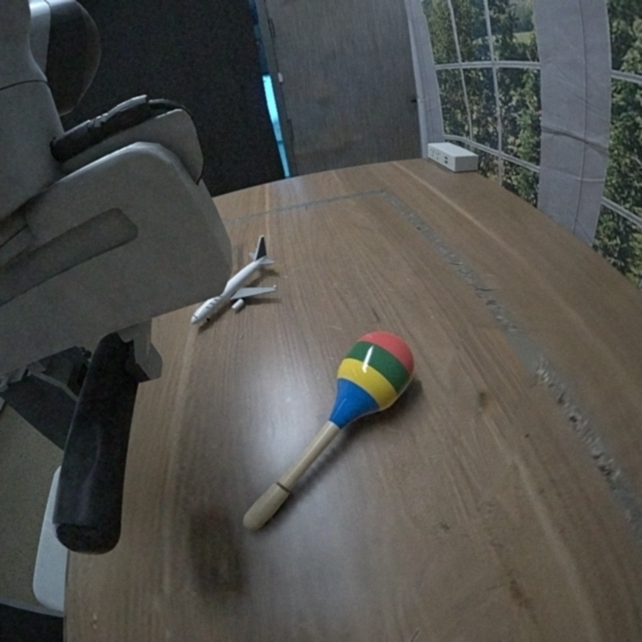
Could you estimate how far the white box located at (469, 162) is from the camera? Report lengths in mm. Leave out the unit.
652

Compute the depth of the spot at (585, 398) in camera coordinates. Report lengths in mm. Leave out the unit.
223

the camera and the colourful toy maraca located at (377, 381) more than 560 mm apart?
no

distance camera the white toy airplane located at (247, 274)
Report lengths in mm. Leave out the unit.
415

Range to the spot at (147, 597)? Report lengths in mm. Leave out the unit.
157

